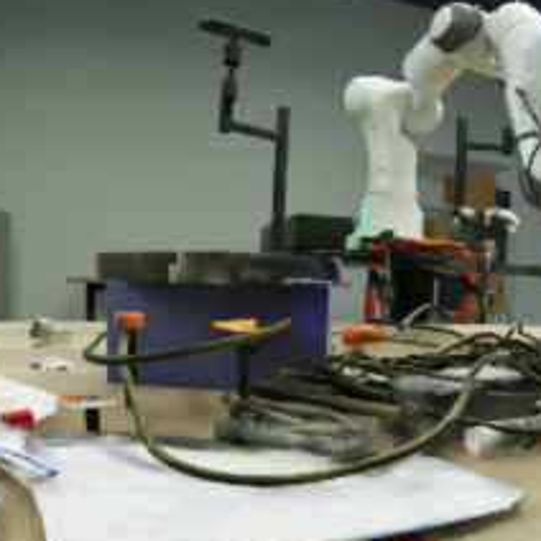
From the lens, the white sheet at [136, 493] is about 182 mm away.
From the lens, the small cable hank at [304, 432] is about 245 mm away.
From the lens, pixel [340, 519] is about 167 mm away.
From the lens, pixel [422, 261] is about 1045 mm away.
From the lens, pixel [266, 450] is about 250 mm away.
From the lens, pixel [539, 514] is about 179 mm away.
